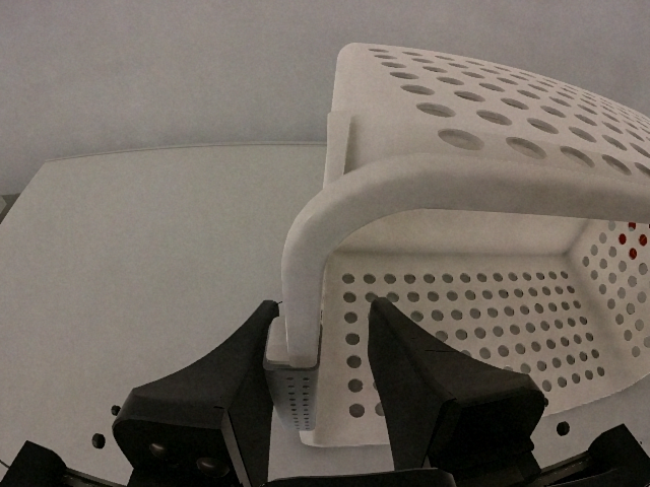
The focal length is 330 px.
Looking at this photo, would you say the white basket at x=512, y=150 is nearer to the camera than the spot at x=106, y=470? Yes
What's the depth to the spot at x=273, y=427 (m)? 0.171 m
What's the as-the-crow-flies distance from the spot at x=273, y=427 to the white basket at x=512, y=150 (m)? 0.182 m
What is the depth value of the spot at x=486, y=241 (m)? 0.249 m
